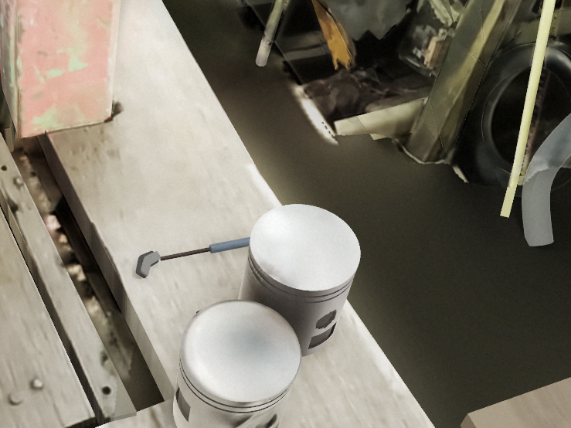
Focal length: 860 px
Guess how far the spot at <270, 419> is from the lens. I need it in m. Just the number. 0.498
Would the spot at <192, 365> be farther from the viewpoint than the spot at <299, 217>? nope
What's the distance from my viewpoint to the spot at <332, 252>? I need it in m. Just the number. 0.525
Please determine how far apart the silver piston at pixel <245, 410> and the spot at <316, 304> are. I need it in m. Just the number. 0.086
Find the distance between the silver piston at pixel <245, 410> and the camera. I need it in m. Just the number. 0.466
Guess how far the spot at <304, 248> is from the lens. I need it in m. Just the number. 0.522
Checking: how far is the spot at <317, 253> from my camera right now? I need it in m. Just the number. 0.521
